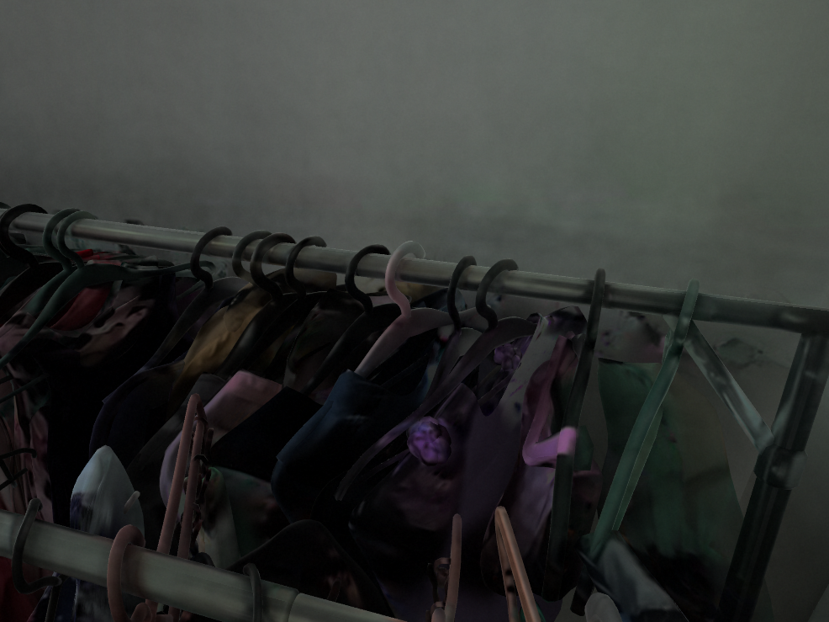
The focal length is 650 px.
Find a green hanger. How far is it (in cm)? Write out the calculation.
Position in the image: (652, 404)
Edge pixels: (605, 537), (699, 281)
Size in pixels = √((699 − 605)² + (537 − 281)²) = 273 px
Actual size ≈ 21.7 cm
Depth = focal length × actual size / size in pixels = 650 × 21.7 / 273 = 51.7 cm
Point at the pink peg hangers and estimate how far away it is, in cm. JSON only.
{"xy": [215, 527], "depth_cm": 56.1}
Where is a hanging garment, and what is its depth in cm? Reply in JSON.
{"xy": [119, 355], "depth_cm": 78.1}
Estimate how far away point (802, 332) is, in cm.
52.1
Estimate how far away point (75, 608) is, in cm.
40.3
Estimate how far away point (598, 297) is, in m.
0.542
